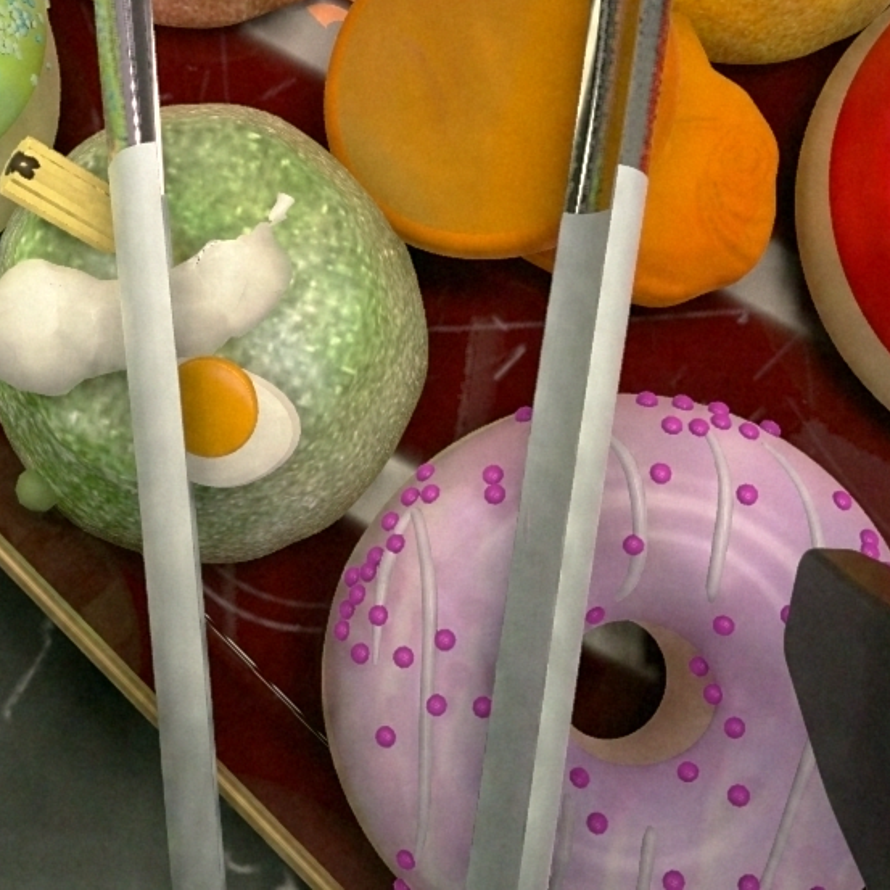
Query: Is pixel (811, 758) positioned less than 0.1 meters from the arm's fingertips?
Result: Yep.
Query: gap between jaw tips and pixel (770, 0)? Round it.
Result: The distance from the fingertips to pixel (770, 0) is 0.10 meters.
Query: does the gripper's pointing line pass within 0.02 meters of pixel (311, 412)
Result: Yep.
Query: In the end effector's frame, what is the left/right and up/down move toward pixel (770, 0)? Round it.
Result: To line the gripper up with pixel (770, 0) in its own frame, it should move 0.05 meters right and 0.04 meters up.
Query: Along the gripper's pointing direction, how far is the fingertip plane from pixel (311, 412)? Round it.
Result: In the pointing direction, the distance still to close between the jaws and pixel (311, 412) is 0.03 meters.
